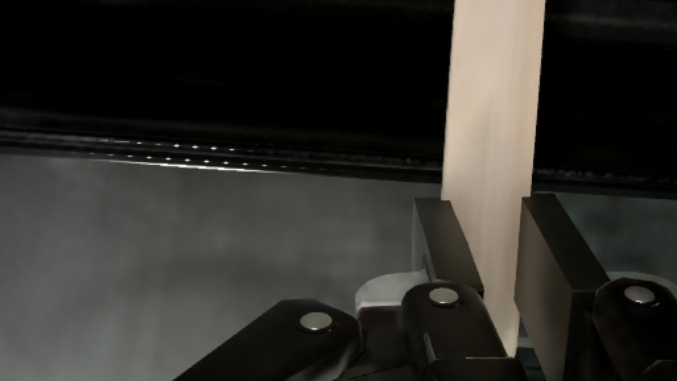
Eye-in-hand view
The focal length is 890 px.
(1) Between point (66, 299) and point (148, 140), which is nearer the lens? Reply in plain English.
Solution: Out of point (148, 140) and point (66, 299), closest to the camera is point (66, 299).
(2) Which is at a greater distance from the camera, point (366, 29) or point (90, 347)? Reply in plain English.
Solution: Between point (90, 347) and point (366, 29), the one that lies farther from the camera is point (366, 29).
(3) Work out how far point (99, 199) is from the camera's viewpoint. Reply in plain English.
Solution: The z-distance from the camera to point (99, 199) is 0.324 metres.
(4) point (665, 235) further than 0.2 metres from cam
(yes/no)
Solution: yes
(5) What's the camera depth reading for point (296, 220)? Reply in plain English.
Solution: Point (296, 220) is at a depth of 0.324 metres.
